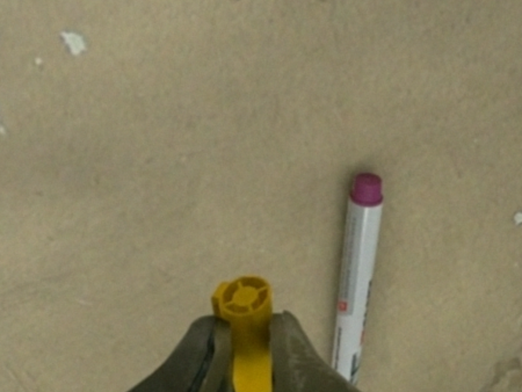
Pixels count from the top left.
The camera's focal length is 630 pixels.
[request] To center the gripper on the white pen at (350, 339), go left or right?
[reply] right
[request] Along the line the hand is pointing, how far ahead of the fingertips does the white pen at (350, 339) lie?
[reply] about 1.6 inches
